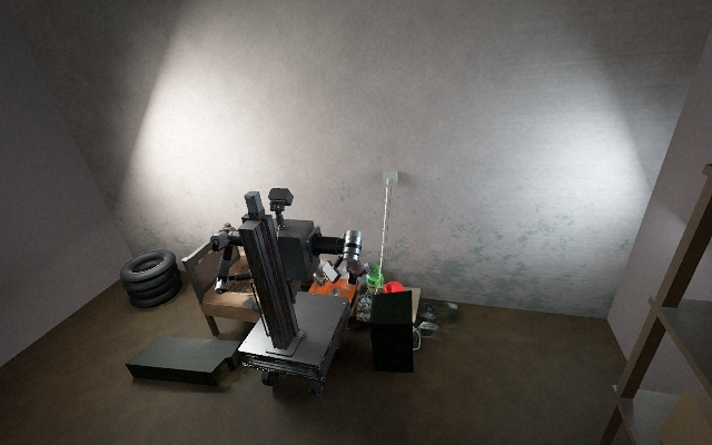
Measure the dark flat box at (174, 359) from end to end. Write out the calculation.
Physical span ≈ 71.6 cm
Opposite edges: (132, 357), (240, 364)
Apparent span = √((240 - 132)² + (364 - 357)²) = 108 px
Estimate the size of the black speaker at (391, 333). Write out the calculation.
Physical span ≈ 49.2 cm
Opposite edges: (390, 292), (392, 371)
Apparent span = √((392 - 390)² + (371 - 292)²) = 79 px
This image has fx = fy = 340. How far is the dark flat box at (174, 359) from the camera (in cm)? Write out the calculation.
Depth = focal length × physical span / apparent span = 340 × 71.6 / 108 = 225.4 cm
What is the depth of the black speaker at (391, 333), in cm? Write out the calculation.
Depth = focal length × physical span / apparent span = 340 × 49.2 / 79 = 211.7 cm
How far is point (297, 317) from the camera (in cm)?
210.8
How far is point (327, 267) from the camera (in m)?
2.495
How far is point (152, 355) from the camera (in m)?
2.267
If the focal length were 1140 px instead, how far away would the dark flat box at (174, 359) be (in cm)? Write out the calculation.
Depth = focal length × physical span / apparent span = 1140 × 71.6 / 108 = 755.8 cm
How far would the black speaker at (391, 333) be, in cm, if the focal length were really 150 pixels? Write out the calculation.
Depth = focal length × physical span / apparent span = 150 × 49.2 / 79 = 93.4 cm
